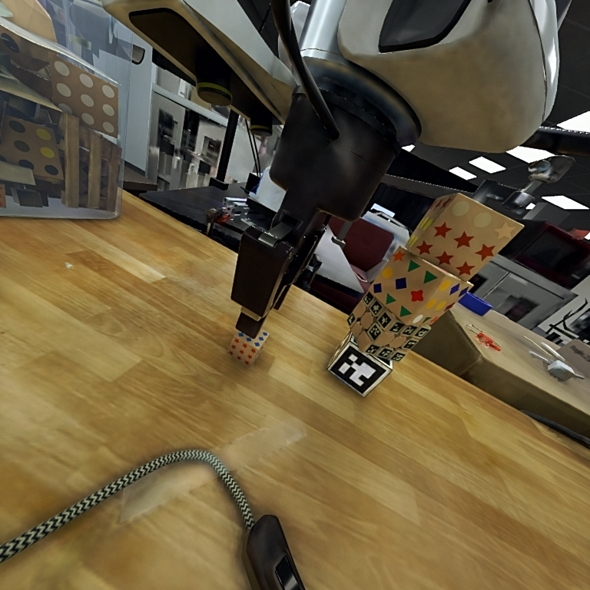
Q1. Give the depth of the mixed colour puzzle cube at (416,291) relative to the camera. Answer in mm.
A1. It's 185 mm away.

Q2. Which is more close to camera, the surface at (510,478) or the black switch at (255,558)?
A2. The nearer one is the black switch at (255,558).

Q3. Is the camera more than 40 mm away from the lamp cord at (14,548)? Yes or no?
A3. Yes.

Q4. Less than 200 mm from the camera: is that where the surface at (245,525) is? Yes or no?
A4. Yes.

